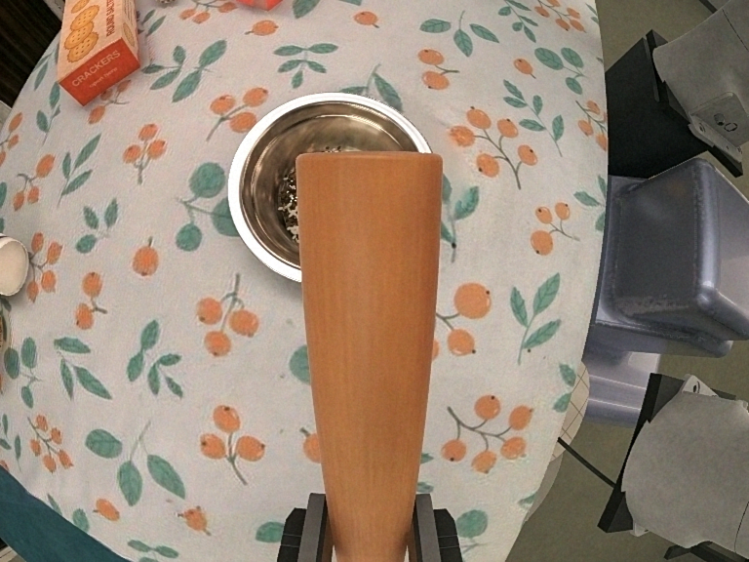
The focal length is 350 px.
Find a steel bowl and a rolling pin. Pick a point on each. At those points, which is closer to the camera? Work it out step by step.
Steel bowl: pixel (296, 132), depth ≈ 22.6 cm
Rolling pin: pixel (376, 409), depth ≈ 6.0 cm
Compare the depths: 6.0 < 22.6
Answer: rolling pin
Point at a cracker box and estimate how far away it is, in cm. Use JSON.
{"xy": [81, 71], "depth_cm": 20.2}
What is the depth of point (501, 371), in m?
0.252
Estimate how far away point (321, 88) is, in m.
0.262
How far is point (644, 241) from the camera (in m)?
0.374
